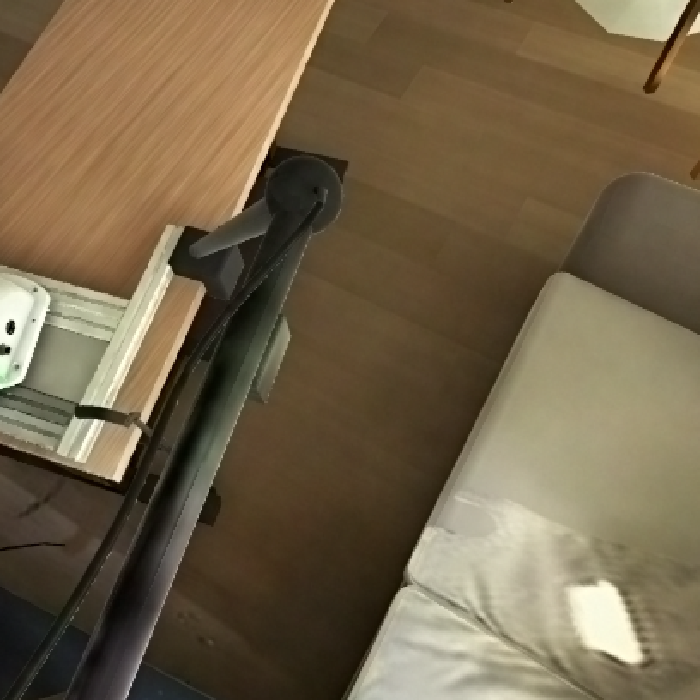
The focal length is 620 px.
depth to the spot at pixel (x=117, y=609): 0.27 m
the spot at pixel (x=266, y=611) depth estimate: 1.46 m
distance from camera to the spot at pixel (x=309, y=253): 1.84 m
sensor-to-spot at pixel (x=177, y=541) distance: 0.29 m
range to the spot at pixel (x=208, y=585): 1.48 m
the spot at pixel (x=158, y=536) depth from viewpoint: 0.28 m
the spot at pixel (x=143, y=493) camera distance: 1.48 m
